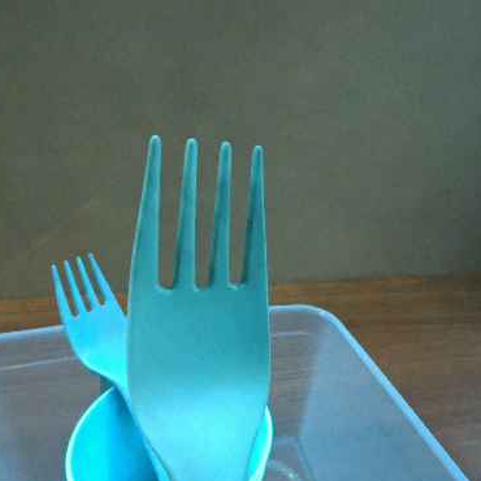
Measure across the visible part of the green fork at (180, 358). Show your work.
True span ≈ 2.5 cm
Opposite edges: (126, 358), (270, 358)
Span in the image = 270 − 126 = 144 px
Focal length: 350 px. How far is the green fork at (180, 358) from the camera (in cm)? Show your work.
Distance = focal length × true span ÷ span in the image = 350 × 2.5 ÷ 144 = 6.1 cm
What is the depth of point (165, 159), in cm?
34.6
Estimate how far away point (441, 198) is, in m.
0.447
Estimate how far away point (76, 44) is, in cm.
29.0
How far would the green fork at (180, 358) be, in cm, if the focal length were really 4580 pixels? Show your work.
Distance = focal length × true span ÷ span in the image = 4580 × 2.5 ÷ 144 = 79.5 cm
